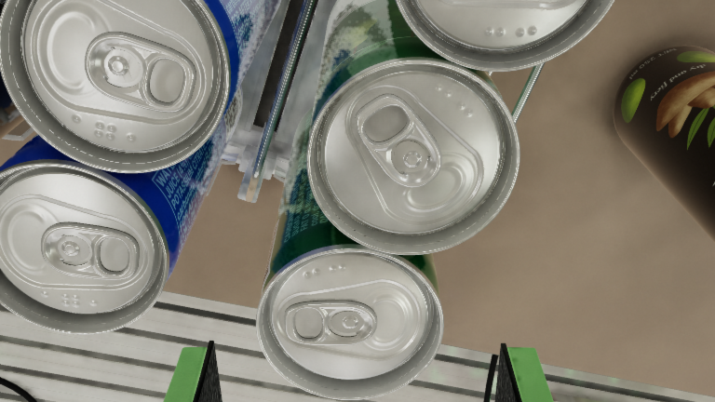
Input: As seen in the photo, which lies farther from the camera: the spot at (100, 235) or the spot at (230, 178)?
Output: Probably the spot at (230, 178).
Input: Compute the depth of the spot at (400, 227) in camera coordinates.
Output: It's roughly 18 centimeters from the lens.
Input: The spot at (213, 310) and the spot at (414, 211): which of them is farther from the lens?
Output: It's the spot at (213, 310).
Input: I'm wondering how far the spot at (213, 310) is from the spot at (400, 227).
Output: About 38 centimeters apart.
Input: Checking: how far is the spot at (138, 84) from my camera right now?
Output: Roughly 16 centimeters.
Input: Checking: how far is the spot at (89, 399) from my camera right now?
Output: Its depth is about 57 centimeters.
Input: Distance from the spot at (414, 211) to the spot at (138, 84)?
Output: About 7 centimeters apart.
